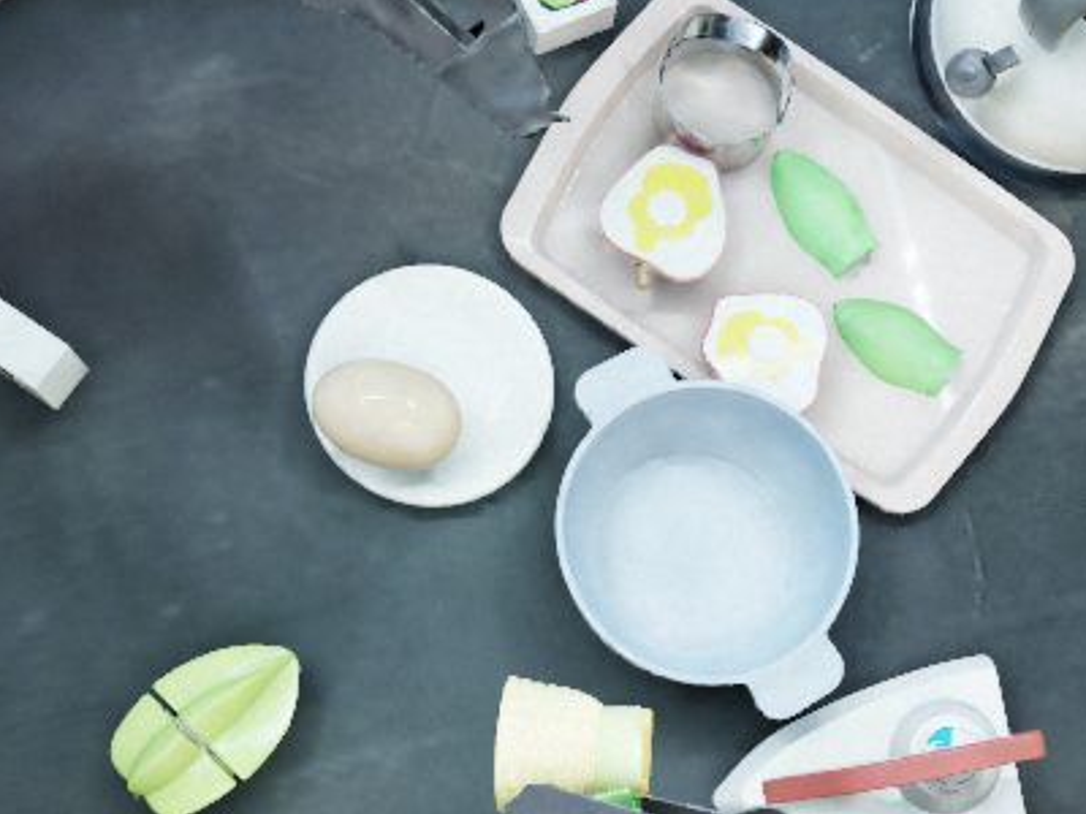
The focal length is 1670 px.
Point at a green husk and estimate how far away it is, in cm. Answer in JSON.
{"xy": [921, 367], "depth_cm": 71.6}
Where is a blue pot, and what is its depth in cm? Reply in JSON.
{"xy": [704, 546], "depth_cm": 70.1}
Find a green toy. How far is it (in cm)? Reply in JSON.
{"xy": [226, 682], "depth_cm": 64.1}
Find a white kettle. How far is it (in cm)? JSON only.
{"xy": [1035, 66], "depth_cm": 69.1}
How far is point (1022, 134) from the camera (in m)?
0.716
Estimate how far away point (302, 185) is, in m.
0.696
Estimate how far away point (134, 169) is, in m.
0.686
